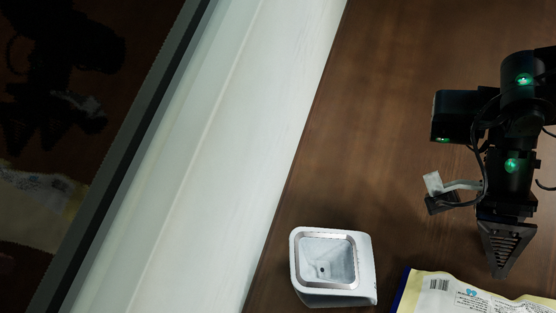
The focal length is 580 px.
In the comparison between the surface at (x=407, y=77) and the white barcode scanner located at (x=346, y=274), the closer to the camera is the white barcode scanner located at (x=346, y=274).
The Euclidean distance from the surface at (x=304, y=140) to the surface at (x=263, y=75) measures 290 mm.
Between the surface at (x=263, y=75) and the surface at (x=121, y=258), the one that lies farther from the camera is the surface at (x=263, y=75).
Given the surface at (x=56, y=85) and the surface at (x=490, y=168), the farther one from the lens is the surface at (x=490, y=168).
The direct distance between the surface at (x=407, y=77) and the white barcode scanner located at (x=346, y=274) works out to 374 mm.
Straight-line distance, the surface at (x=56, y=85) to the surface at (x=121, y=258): 157 mm.
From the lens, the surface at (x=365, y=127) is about 912 mm away.
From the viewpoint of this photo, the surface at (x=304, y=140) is 909 mm away.
